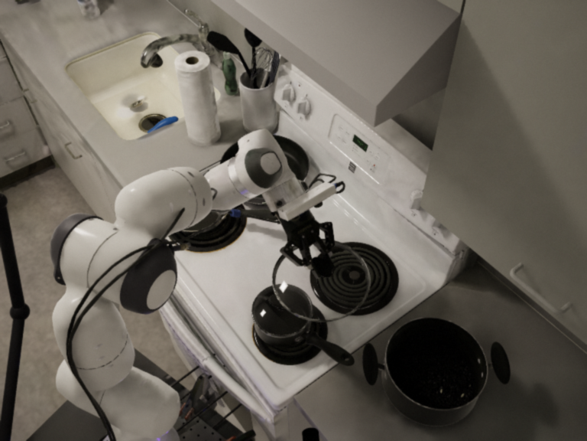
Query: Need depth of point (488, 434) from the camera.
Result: 1.32 metres.
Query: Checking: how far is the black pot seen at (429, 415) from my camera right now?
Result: 1.27 metres.
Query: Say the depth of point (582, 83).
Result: 0.73 metres.
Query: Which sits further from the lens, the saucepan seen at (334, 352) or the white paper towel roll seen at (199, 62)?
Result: The white paper towel roll.
